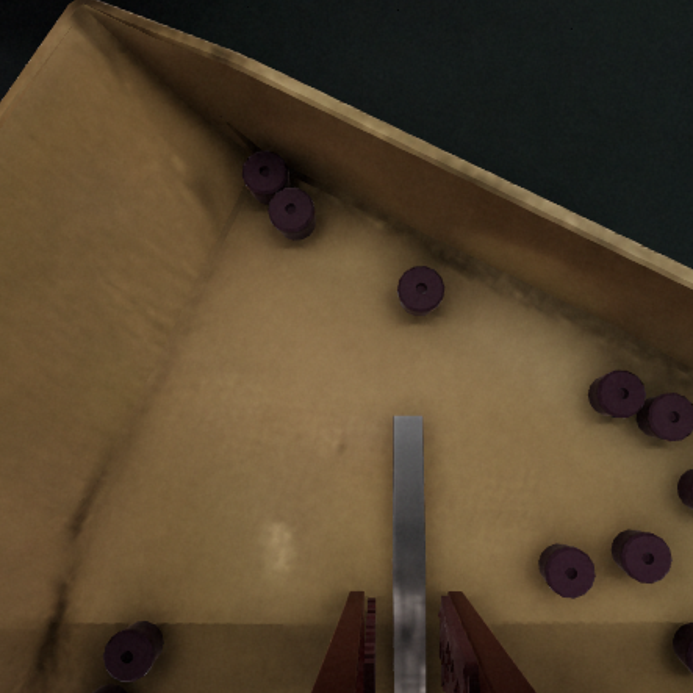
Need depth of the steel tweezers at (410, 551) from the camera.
14.4 cm from the camera.
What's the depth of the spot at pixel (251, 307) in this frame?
The camera is 16.2 cm from the spot at pixel (251, 307).
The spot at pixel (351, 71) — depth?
About 17.4 cm.
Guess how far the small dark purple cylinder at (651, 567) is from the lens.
Roughly 13.3 cm from the viewpoint.
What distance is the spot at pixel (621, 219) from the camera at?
16.1 cm or so.
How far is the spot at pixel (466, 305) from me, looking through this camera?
Somewhere near 15.7 cm.
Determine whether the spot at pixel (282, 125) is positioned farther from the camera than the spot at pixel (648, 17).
No
